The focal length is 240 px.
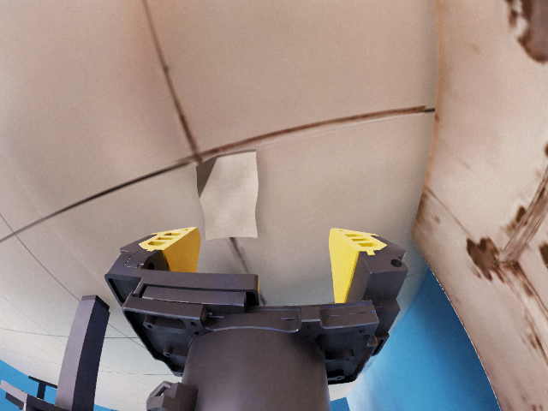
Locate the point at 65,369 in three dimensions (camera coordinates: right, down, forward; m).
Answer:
(-0.297, 0.234, 0.190)

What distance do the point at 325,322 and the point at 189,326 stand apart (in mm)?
48

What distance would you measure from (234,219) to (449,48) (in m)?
0.267

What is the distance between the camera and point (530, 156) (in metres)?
0.093

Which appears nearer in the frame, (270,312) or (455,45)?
(270,312)

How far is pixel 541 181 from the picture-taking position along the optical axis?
8.7 cm

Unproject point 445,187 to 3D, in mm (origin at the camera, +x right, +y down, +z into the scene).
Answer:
(175, -19, 201)

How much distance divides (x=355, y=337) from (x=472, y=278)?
0.611 feet

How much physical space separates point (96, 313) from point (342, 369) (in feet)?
1.240

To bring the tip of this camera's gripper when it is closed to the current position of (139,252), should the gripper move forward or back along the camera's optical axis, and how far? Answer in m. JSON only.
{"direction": "back", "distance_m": 0.071}

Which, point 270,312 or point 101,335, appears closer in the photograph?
point 270,312

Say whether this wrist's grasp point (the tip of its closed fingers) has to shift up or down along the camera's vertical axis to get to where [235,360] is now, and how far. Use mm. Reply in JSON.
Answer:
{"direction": "down", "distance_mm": 24}

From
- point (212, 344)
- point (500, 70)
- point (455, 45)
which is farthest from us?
point (455, 45)

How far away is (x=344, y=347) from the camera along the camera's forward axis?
8.7 centimetres

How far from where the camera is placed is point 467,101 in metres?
0.140

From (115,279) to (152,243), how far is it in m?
0.039

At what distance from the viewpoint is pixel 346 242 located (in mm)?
128

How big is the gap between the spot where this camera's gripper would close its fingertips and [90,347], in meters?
0.332

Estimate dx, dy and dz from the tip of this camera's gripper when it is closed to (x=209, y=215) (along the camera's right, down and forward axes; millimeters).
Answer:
(-58, -13, 62)

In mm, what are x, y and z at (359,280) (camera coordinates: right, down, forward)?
(41, 36, 108)

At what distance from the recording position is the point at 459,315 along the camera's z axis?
0.629 feet

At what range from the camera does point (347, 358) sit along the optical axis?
85 millimetres

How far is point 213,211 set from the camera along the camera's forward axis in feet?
0.775

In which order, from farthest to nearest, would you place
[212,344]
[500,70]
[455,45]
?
[455,45]
[500,70]
[212,344]

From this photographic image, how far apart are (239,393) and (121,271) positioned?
0.229 ft

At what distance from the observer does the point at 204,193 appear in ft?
0.719
